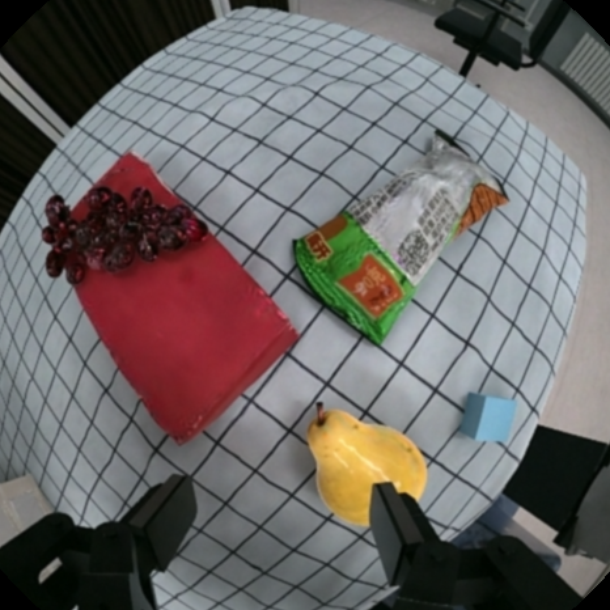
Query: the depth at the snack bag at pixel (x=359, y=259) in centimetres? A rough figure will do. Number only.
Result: 18
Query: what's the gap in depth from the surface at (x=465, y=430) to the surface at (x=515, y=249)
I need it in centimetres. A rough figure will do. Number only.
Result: 4
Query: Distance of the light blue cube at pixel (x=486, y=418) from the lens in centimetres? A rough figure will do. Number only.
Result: 16
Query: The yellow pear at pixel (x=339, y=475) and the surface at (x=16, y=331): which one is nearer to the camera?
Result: yellow pear at pixel (x=339, y=475)
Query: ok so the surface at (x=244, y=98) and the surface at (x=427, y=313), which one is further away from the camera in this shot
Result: surface at (x=244, y=98)
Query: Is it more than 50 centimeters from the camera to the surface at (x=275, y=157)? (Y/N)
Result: N
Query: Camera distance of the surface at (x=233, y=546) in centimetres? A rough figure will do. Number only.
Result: 18
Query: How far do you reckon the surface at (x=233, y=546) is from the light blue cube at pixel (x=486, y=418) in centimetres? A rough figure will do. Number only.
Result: 25
